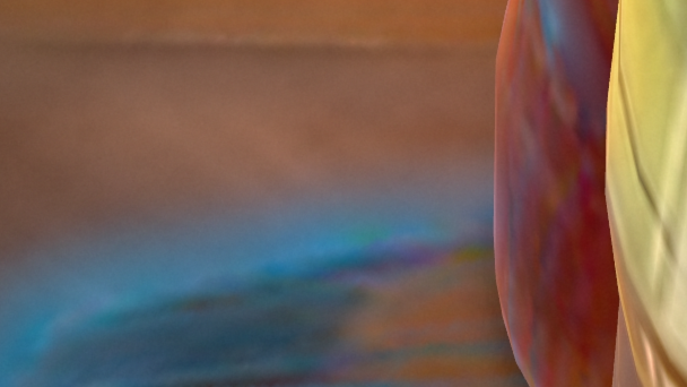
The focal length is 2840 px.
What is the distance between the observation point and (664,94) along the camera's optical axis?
20.6cm

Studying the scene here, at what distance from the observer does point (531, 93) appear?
32.8 centimetres

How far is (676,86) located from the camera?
8.02 inches

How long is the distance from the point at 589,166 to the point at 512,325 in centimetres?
4.9

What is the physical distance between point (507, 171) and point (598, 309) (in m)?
0.021

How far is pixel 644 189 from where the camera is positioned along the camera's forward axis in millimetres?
218

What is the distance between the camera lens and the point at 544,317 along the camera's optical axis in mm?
351

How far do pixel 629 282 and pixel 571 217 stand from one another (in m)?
0.100

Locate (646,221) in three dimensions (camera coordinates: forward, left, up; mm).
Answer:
(220, -23, -2)

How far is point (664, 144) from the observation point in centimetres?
21.0

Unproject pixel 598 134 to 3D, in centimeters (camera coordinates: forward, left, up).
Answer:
(31.6, -2.8, 0.7)

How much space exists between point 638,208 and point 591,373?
129 mm

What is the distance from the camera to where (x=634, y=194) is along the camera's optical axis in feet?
0.726

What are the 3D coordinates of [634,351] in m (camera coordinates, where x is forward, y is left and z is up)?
(0.239, -0.025, -0.013)

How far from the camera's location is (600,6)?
301 mm

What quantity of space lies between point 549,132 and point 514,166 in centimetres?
1.4

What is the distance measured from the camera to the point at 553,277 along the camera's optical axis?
342 millimetres
